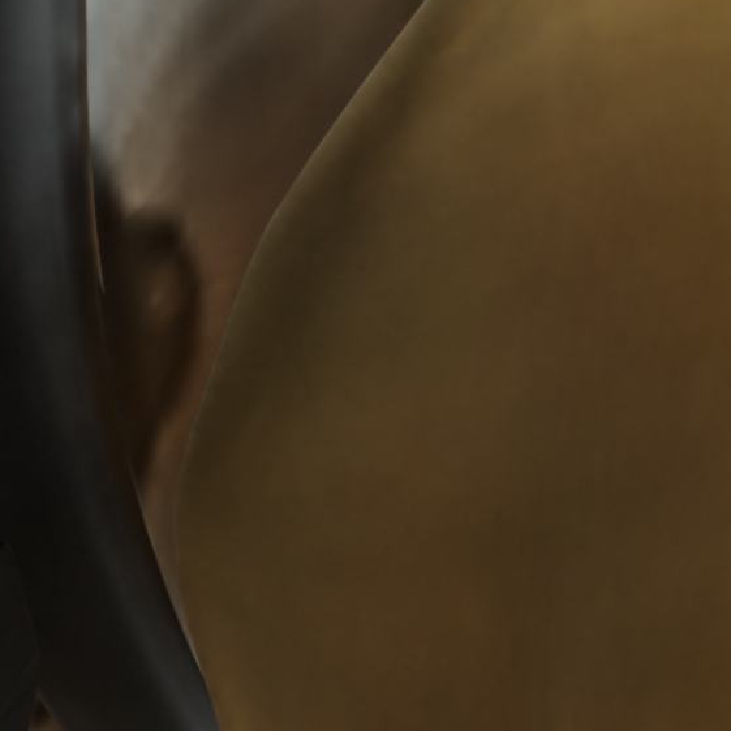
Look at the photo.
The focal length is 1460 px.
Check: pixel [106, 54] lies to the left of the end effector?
yes
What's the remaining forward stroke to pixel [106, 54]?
about 10 mm
